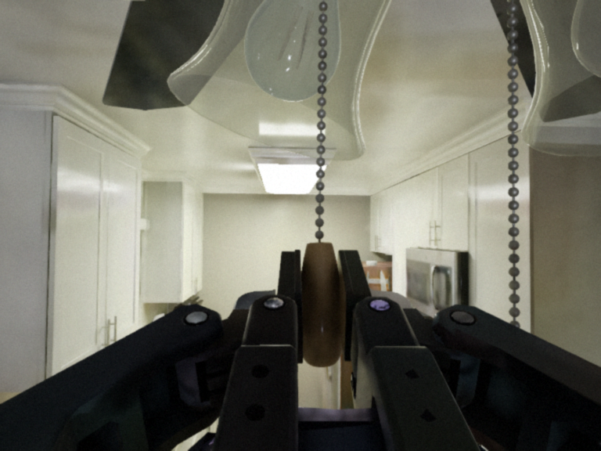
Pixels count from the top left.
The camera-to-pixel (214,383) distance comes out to 3.5 inches.
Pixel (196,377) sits 3.4 inches from the camera.
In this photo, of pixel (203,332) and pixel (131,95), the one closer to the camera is pixel (203,332).
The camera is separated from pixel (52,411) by 2.5 inches.
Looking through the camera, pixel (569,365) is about 2.9 inches away.
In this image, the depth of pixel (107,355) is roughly 3.0 inches.
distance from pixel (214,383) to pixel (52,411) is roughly 1.3 inches
